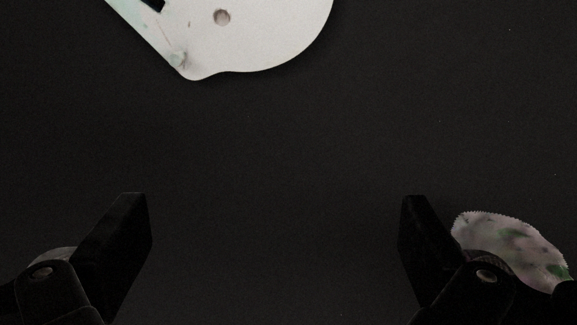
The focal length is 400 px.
**Question:** Current distance from fingertips to pixel <0, 79> (cm)? Use a full sentence.
**Answer:** From the fingertips, the distance to pixel <0, 79> comes to 34.6 centimeters.

**Question:** Compute the distance between the fingertips and pixel <319, 215>. Report lengths in cm. Use a full sentence.
**Answer:** Pixel <319, 215> sits 27.9 centimeters from the gripper's fingertips.

**Question:** Pixel <181, 111> within 12 centimeters of the fingers' ends? (Y/N)
**Answer:** N

